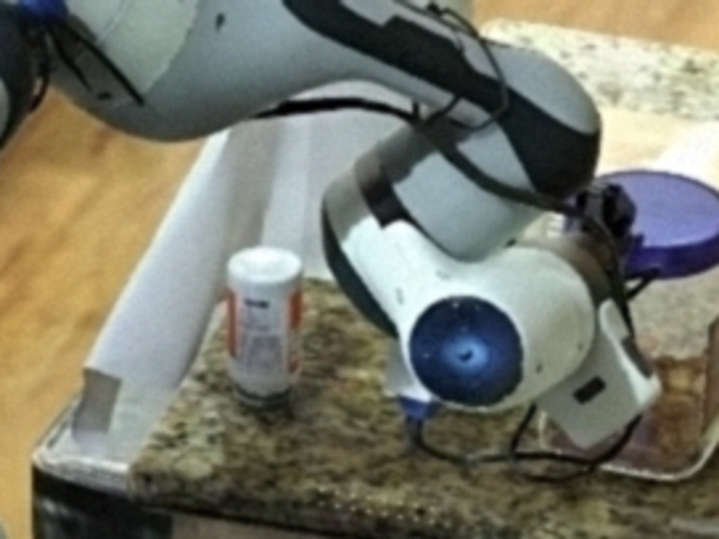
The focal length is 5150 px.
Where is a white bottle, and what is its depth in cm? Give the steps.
Pixel: (257, 297)
Edges: (265, 248), (265, 395)
Apparent span = 395 - 248 = 147 px
Real span: about 9.9 cm
Distance = focal length * real span / apparent span = 5150 * 9.9 / 147 = 346.8 cm
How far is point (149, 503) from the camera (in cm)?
343.4
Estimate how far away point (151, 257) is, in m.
3.567
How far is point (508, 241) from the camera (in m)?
3.090
